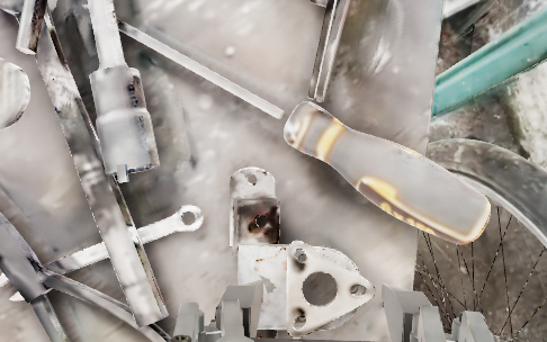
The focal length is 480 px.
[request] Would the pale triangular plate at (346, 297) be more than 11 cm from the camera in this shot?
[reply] yes
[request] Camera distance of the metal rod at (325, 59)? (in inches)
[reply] 9.4 in or so.
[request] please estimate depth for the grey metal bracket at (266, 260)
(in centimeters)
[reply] I'd estimate 24.0 cm.
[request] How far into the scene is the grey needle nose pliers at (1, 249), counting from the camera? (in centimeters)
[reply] About 26.8 cm from the camera.
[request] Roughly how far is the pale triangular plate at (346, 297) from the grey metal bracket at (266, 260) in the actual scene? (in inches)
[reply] ~1.7 in
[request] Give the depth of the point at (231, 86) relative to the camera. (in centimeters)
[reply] I'd estimate 26.0 cm.
